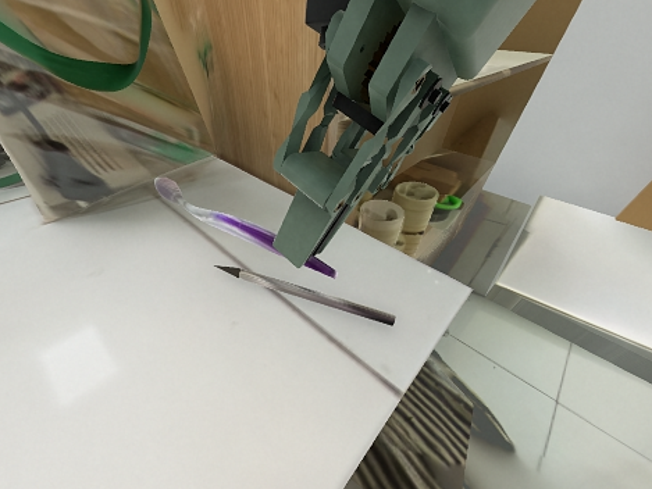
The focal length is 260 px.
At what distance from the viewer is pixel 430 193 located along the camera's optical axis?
26.47 inches

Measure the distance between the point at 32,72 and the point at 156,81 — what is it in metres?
0.087

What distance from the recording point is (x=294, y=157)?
4.16 inches

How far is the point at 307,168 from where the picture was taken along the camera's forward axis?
0.343ft

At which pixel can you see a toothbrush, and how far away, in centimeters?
(231, 221), 18.1 centimeters

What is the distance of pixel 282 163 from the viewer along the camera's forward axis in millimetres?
107

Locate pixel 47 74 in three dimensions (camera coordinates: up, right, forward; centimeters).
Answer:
(13.4, -21.6, 18.5)

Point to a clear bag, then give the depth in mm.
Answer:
[132, 113], 239 mm

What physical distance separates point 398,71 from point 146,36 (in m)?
0.218

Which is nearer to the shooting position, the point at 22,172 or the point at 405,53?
the point at 405,53

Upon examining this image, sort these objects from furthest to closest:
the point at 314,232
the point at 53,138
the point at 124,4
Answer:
the point at 53,138 > the point at 124,4 > the point at 314,232

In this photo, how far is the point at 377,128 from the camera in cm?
10.1

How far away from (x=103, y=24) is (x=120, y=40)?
1.4cm

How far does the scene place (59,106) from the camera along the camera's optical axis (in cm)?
20.1

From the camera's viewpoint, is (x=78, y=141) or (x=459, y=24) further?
(x=78, y=141)

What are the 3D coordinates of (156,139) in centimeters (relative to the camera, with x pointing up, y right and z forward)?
(12.0, -19.1, 27.6)

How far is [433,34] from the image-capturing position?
0.078 metres

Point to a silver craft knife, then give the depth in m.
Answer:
(376, 314), 0.180 m

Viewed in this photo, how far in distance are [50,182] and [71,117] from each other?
0.065 metres

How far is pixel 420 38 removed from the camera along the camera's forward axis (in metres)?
0.073
